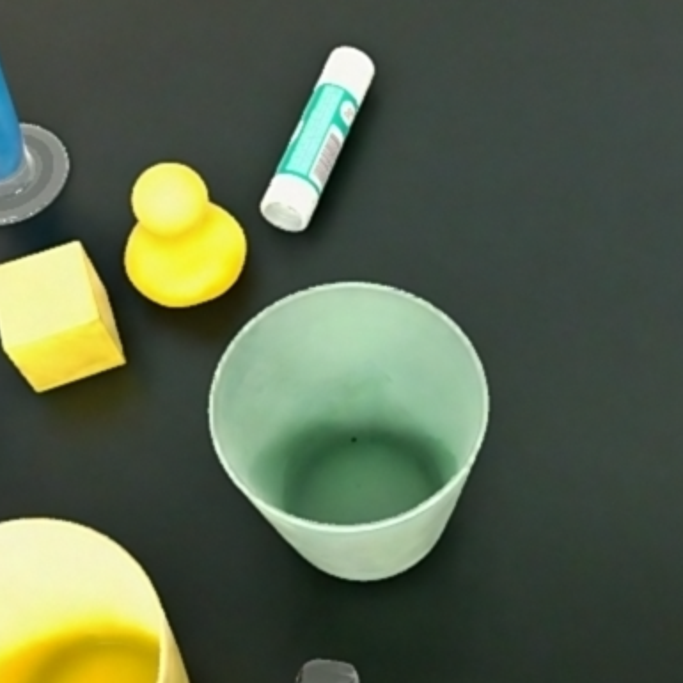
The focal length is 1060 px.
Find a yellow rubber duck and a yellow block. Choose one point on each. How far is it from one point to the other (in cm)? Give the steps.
Yellow rubber duck: at (174, 254), depth ≈ 38.9 cm
Yellow block: at (45, 297), depth ≈ 36.9 cm
Gap in the image plane ≈ 4.5 cm
Depth gap = 38.9 - 36.9 = 2.0 cm
Total distance = √(gap in the image plane² + depth gap²) = √(4.5² + 2.0²) = 4.9 cm
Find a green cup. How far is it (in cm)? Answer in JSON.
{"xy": [350, 394], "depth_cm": 35.6}
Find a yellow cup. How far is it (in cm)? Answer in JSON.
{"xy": [45, 680], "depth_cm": 34.1}
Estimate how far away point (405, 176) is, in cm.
42.8
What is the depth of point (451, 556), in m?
0.357
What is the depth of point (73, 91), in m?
0.457
